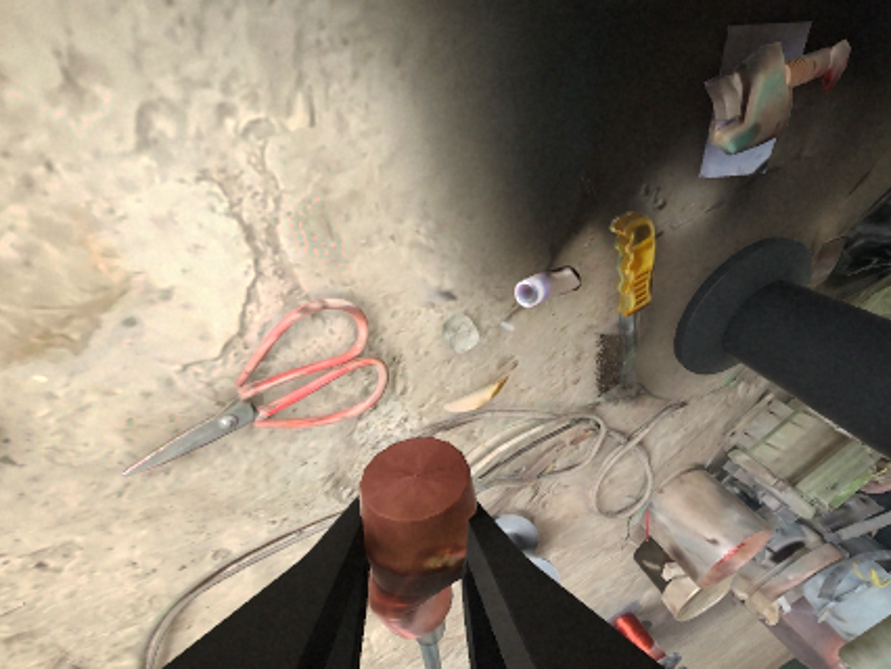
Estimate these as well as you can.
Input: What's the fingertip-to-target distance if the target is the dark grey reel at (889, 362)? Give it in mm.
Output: Looks like 421 millimeters.
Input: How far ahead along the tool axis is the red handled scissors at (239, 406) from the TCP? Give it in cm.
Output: 17.5 centimeters forward.
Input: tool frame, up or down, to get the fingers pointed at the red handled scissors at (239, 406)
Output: It's down.
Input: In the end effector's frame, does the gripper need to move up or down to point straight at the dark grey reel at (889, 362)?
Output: It's down.
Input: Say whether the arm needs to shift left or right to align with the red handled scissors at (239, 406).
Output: That's left.
